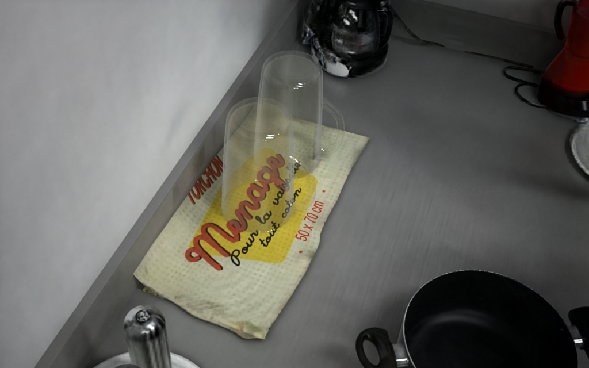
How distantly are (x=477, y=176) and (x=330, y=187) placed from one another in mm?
294

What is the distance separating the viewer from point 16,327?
822 millimetres

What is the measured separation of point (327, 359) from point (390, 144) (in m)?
0.515

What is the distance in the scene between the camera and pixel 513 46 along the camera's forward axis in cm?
157.5

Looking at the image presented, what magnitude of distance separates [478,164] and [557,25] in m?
0.336

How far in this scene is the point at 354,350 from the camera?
41.27 inches

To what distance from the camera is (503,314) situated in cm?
108.0

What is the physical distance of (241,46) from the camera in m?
1.325

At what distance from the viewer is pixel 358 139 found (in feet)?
4.537

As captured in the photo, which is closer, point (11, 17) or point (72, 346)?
point (11, 17)

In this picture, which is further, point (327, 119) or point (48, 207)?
point (327, 119)

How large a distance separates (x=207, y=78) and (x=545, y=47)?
2.671 ft

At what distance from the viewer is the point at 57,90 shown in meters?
0.765

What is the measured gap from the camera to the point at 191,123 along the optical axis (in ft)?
3.878

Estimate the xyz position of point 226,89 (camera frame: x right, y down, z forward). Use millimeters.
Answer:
(-130, -182, 1310)

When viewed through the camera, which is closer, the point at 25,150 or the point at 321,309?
the point at 25,150

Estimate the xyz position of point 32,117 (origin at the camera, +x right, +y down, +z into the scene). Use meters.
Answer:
(-0.283, -0.072, 0.735)

